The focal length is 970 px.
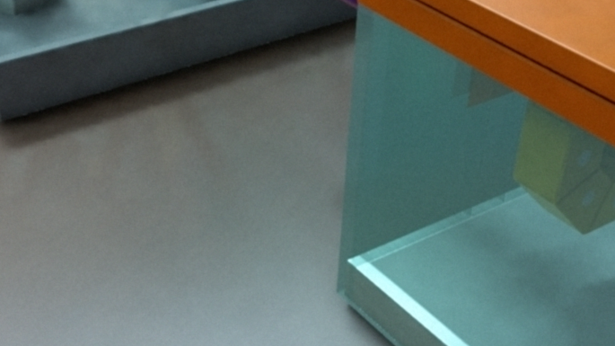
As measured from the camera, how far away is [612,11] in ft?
0.35

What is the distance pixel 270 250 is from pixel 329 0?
90 mm

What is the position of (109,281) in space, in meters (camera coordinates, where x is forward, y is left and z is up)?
(0.155, 0.032, -0.017)

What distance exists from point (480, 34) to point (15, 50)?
0.13 m

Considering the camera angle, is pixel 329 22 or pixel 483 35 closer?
pixel 483 35

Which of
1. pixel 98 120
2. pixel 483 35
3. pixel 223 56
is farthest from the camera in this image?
pixel 223 56

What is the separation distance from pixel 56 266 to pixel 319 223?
0.149 ft

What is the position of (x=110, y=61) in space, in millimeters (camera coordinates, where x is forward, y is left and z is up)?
(203, 41, 23)

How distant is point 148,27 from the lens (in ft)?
0.67

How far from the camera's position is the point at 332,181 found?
182 millimetres

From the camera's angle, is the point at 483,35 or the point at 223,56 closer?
the point at 483,35

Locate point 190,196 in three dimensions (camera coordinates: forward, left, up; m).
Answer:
(0.176, 0.021, -0.004)

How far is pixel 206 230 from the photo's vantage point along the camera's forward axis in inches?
6.59

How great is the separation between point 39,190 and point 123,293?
3.4cm

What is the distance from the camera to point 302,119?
7.91 inches

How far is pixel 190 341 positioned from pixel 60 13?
11.5cm

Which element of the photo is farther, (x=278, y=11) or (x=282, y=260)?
(x=278, y=11)

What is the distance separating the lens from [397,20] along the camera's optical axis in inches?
4.72

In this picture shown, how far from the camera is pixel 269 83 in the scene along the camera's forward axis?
0.701ft

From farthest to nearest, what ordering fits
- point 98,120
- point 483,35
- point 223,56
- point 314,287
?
1. point 223,56
2. point 98,120
3. point 314,287
4. point 483,35

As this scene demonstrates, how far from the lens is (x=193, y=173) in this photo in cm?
18.2

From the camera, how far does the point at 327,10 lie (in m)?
0.23

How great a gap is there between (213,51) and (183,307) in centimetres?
8.4
